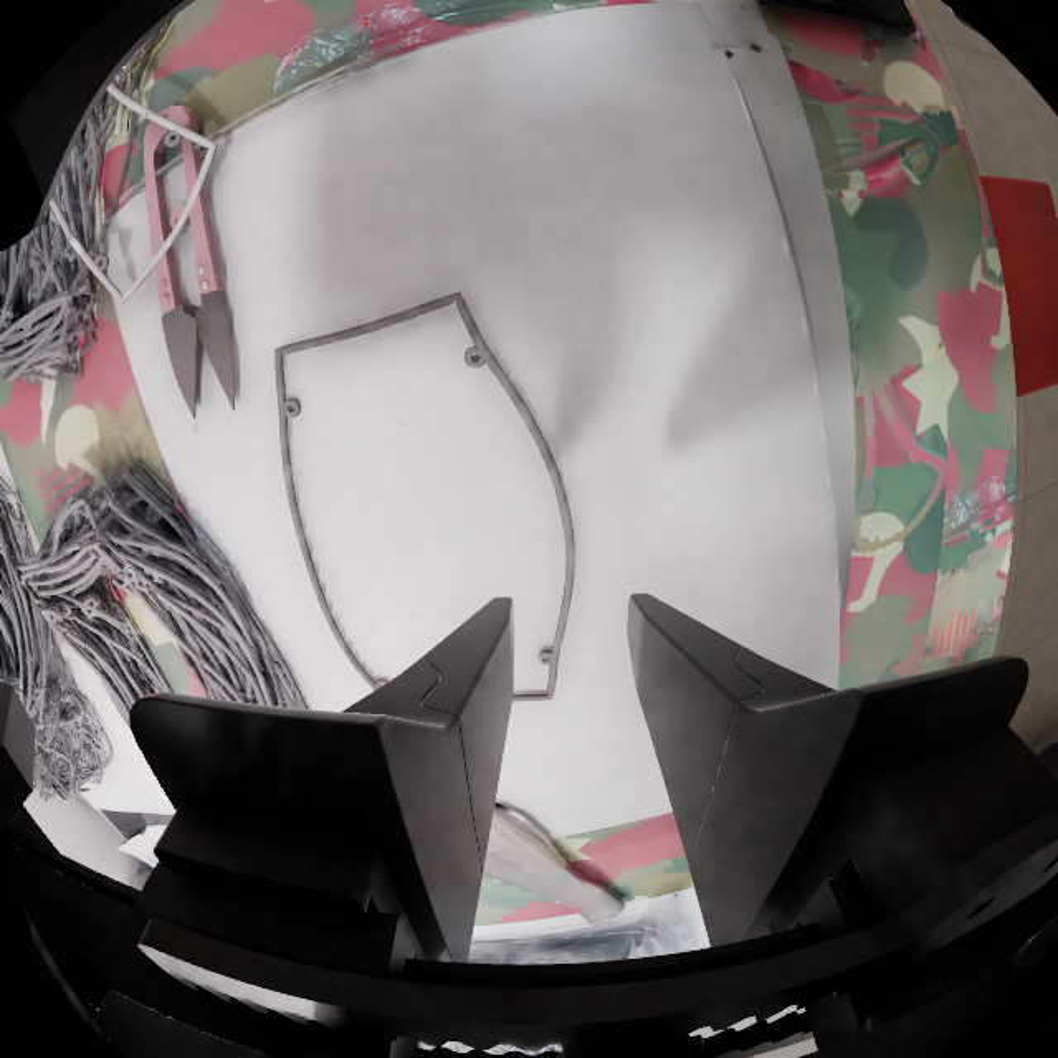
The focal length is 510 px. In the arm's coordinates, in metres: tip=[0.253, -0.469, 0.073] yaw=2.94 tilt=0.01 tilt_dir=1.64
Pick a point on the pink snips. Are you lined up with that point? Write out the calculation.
Pink snips: pixel (210, 291)
Going straight down, the gripper lands at: (559, 542)
Gap right in the image ≈ -0.102 m
Gap up in the image ≈ 0.083 m
Image right, in the arm's axes = (cos(yaw), sin(yaw)) = (cos(2.94), sin(2.94)) = (-0.980, 0.200)
Image up, in the arm's axes = (-sin(yaw), cos(yaw)) = (-0.200, -0.980)
Move = gap right × image right + gap up × image up = -0.102 × (-0.980, 0.200) + 0.083 × (-0.200, -0.980) = (0.083, -0.102) m
New position = tip + move = (0.253, -0.469) + (0.083, -0.102) = (0.336, -0.571) m
Distance to move = √(0.083² + (-0.102)²) = 0.132 m
Lined up (within 0.02 m)? 0.132 ≥ 0.02, so no
